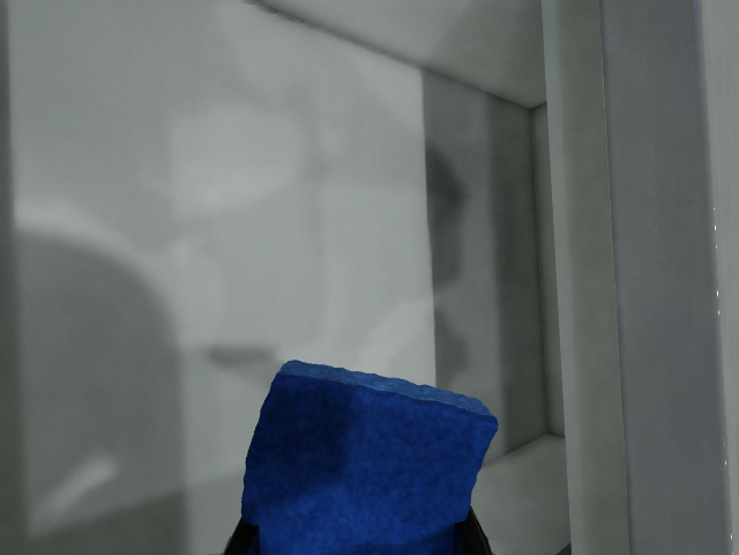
What is the direct line distance between point (x=428, y=328) and the blue sponge at (x=371, y=451) in millimeters? Leave out the unit.

238

Give me the range from the camera to point (x=598, y=508). I need it in millimeters. Leave out the unit.

212

Give me the direct distance from point (x=32, y=290) to point (x=574, y=133). I need it in millimeters. Leave out the unit.

306

